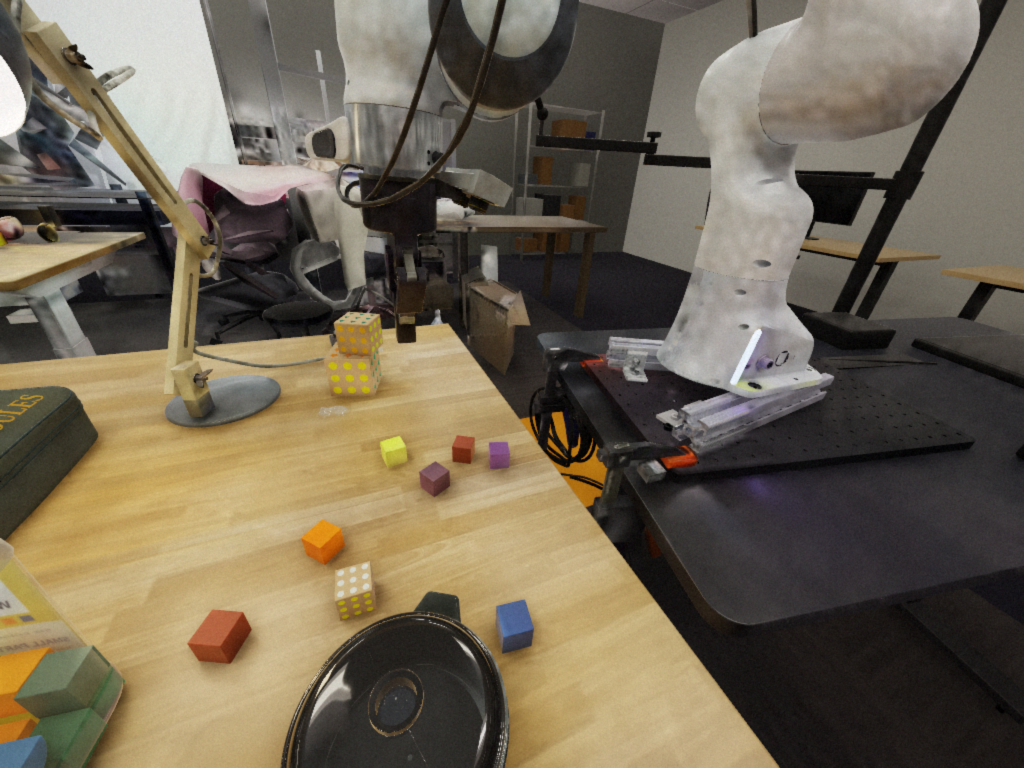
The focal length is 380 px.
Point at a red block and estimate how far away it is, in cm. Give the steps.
Position in the image: (215, 636)
Endpoints: (201, 624), (239, 648)
Span in pixels = sqrt((239 - 201)^2 + (648 - 624)^2) = 45 px
True span: about 3.5 cm
Depth = focal length * true span / span in pixels = 380 * 3.5 / 45 = 29.6 cm
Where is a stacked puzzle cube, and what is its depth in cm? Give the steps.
Position in the image: (347, 372)
Endpoints: (325, 369), (381, 369)
Span in pixels = 381 - 325 = 56 px
True span: about 9.3 cm
Depth = focal length * true span / span in pixels = 380 * 9.3 / 56 = 63.1 cm
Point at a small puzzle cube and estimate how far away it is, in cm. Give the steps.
Position in the image: (359, 595)
Endpoints: (349, 567), (359, 614)
Span in pixels = sqrt((359 - 349)^2 + (614 - 567)^2) = 48 px
True span: about 4.0 cm
Depth = focal length * true span / span in pixels = 380 * 4.0 / 48 = 31.7 cm
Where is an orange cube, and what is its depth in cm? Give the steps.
Position in the image: (332, 540)
Endpoints: (308, 555), (337, 527)
Span in pixels = sqrt((337 - 308)^2 + (555 - 527)^2) = 40 px
True span: about 3.8 cm
Depth = focal length * true span / span in pixels = 380 * 3.8 / 40 = 36.1 cm
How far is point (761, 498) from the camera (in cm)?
41.7
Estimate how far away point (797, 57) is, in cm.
35.2
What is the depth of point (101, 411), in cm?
56.1
